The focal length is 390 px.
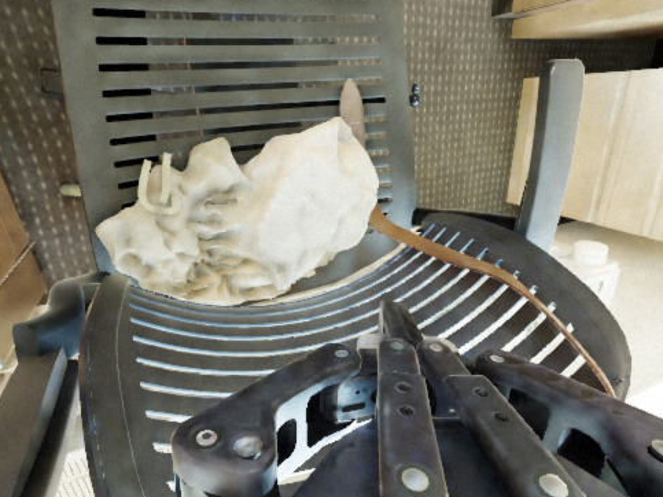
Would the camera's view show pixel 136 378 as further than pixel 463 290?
No

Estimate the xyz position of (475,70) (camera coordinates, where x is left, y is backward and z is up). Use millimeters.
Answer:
(-408, -1133, 498)

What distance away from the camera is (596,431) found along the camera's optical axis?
0.312ft

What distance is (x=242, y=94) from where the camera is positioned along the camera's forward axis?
1.759ft

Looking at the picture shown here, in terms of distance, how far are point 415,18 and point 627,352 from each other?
94.9 cm

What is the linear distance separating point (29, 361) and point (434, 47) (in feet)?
3.600

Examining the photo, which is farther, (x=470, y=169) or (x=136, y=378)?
(x=470, y=169)

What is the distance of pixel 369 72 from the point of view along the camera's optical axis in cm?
57.2

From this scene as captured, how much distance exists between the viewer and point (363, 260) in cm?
69.8

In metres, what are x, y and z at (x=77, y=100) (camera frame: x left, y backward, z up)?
(0.272, -0.435, 0.156)

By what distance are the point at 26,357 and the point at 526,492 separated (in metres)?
0.379

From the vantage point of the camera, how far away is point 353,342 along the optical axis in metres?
0.416

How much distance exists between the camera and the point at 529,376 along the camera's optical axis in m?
0.109

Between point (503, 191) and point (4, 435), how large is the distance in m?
1.373

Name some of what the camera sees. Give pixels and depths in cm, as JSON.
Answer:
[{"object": "crumpled cream cloth", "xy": [271, 203], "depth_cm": 48.4}, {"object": "brown strap", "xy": [428, 249], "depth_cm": 49.0}]

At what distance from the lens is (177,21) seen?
18.51 inches

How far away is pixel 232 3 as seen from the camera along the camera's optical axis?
1.600 ft

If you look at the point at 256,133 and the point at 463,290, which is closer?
the point at 463,290
